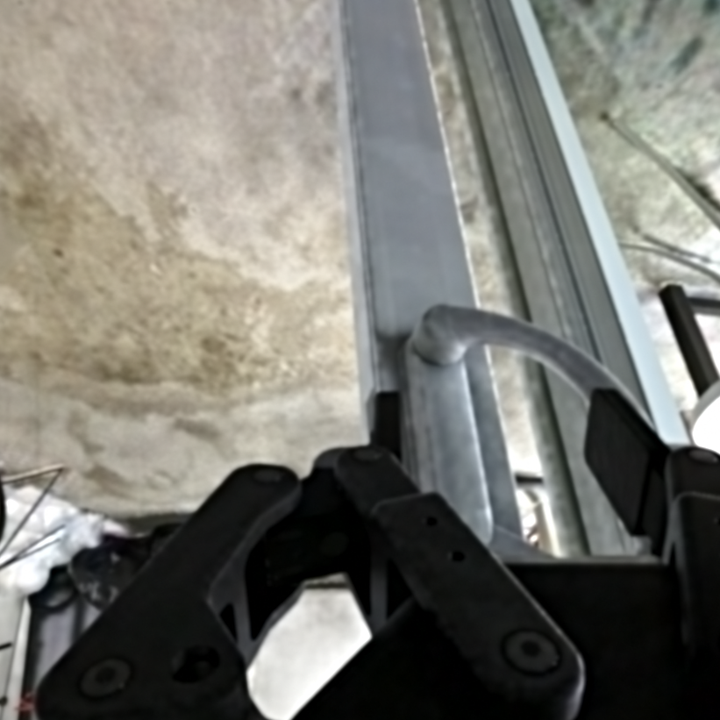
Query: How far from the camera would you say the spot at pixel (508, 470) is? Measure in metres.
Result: about 0.259 metres
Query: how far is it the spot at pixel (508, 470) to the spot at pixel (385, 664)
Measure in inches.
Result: about 7.6 inches
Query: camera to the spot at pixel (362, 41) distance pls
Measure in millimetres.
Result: about 411 millimetres
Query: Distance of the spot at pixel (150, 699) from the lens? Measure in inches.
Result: about 2.7 inches
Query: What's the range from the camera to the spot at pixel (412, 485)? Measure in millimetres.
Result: about 109 millimetres
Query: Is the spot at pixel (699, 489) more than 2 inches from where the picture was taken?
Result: yes
